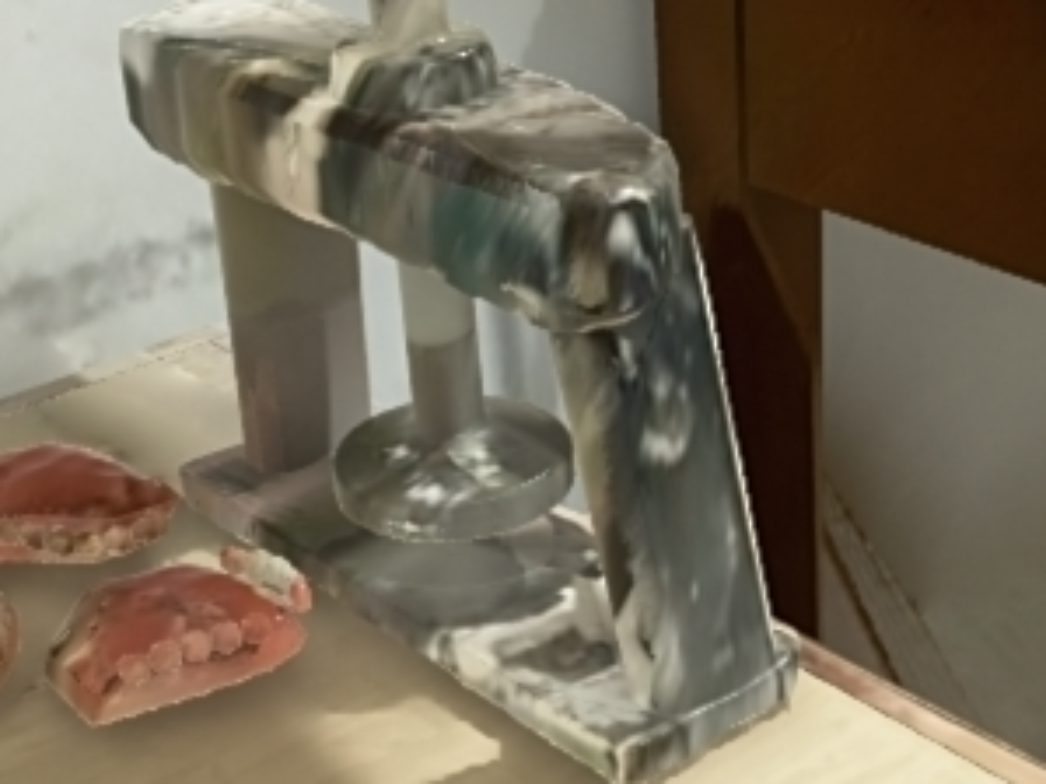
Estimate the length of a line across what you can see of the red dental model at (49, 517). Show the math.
Real size: about 3.1 cm
Opposite edges: (48, 444), (51, 563)
Size in pixels = sqrt((51 - 48)^2 + (563 - 444)^2) = 119 px
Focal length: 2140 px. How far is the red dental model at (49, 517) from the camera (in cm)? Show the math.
Depth = focal length * real size / size in pixels = 2140 * 3.1 / 119 = 55.7 cm
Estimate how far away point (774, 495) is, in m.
0.870
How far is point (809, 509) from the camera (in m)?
0.888
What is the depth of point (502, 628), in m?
0.498
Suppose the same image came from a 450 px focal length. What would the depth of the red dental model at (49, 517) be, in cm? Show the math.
Depth = focal length * real size / size in pixels = 450 * 3.1 / 119 = 11.7 cm
